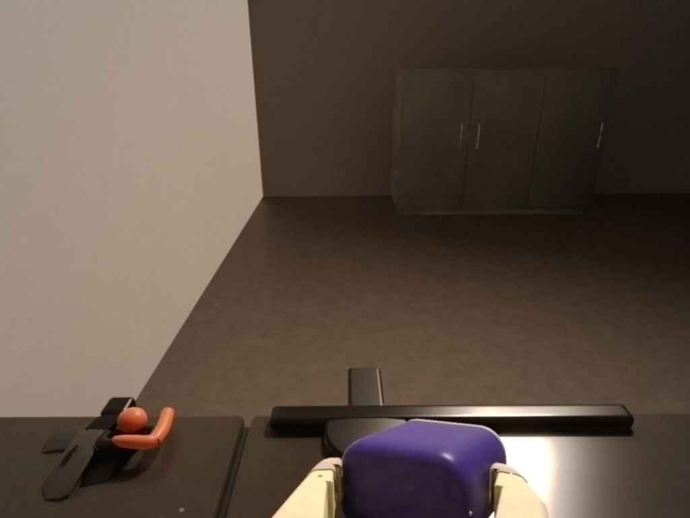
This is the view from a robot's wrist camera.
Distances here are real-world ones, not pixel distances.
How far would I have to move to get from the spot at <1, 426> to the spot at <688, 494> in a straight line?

0.30 metres

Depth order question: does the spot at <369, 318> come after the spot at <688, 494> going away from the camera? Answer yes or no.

yes

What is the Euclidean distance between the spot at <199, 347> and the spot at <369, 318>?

0.62 metres

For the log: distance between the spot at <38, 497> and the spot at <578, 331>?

1.76 metres

